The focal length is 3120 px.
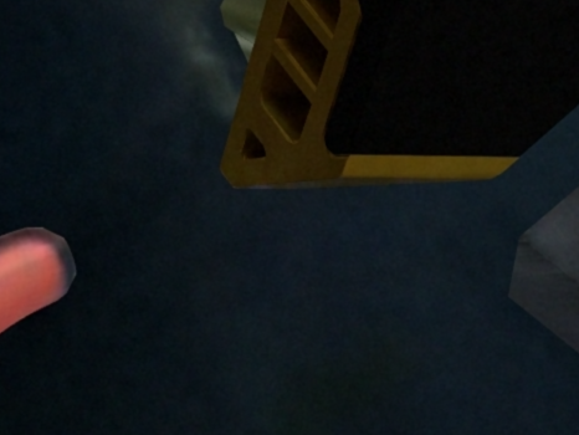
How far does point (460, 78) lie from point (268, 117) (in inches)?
1.25

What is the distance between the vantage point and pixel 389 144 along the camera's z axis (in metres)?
0.438

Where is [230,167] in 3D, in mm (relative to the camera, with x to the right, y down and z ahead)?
(-9, -8, 466)

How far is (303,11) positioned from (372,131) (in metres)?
0.019

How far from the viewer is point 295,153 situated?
1.468ft

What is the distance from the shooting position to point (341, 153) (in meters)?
0.436

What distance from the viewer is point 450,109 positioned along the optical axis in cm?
44.0

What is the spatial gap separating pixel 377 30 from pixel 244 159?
4.9 centimetres

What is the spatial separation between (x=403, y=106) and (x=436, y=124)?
0.40 inches

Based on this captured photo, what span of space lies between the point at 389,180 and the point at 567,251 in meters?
0.174

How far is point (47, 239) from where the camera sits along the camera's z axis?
63.3 cm

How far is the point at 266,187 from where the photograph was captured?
1.533 feet

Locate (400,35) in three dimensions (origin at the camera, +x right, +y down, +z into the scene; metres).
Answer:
(0.015, -0.024, 0.419)

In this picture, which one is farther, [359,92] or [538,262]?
[538,262]

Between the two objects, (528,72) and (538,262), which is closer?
(528,72)

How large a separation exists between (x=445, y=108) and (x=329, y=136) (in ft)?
0.055

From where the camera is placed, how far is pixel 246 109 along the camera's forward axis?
45.6 centimetres

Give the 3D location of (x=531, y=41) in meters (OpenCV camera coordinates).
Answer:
(0.034, -0.025, 0.437)

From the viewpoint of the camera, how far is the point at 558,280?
24.52 inches

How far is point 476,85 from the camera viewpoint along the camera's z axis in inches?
17.26
